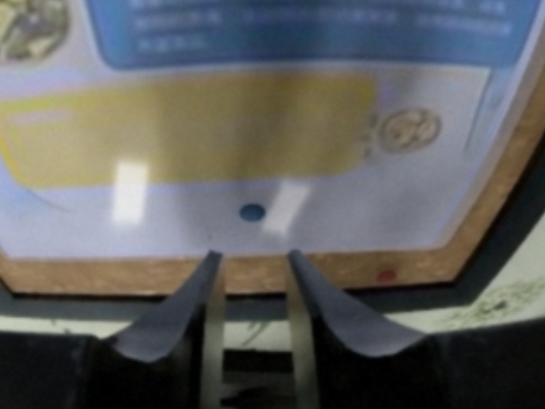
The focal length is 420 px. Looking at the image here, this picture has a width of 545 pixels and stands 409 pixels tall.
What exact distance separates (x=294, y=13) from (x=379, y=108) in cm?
4.1

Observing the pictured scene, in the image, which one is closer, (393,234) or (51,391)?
(51,391)

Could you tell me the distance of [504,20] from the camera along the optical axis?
0.331ft

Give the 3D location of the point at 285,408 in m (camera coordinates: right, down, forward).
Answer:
(0.013, 0.149, 0.285)

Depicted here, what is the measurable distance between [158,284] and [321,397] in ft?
0.460

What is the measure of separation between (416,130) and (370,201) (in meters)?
0.037

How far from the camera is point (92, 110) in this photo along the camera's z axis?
0.117 metres

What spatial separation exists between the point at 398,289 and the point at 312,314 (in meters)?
0.142

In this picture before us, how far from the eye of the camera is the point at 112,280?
19.7 centimetres

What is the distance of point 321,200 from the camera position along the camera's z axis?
15.7 centimetres

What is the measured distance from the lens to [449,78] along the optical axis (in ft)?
0.383

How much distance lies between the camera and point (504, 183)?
0.519 ft

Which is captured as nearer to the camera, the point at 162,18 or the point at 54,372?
the point at 54,372

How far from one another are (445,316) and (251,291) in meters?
0.163

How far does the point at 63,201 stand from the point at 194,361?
96 mm

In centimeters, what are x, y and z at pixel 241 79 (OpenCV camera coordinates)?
(-0.8, -3.5, 11.4)

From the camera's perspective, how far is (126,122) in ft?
0.400

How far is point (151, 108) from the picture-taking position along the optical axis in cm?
11.9

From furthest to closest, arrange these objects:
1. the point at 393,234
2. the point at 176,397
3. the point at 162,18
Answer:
the point at 393,234, the point at 162,18, the point at 176,397

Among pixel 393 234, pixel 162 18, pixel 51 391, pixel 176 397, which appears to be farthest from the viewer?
pixel 393 234

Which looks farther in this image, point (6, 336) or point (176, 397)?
point (176, 397)

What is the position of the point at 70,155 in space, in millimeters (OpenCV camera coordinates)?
(-67, -17, 130)

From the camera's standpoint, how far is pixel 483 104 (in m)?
0.125
